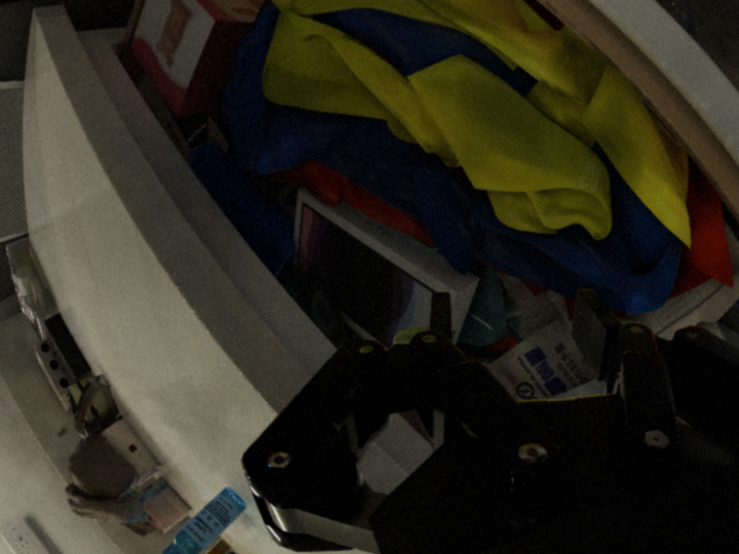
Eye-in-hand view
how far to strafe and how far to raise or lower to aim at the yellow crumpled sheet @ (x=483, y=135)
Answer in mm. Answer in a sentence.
Move 5 mm left and 69 mm up to align with the yellow crumpled sheet @ (x=483, y=135).
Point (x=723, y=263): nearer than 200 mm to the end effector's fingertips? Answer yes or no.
yes
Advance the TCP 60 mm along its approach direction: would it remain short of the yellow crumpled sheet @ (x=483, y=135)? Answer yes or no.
yes
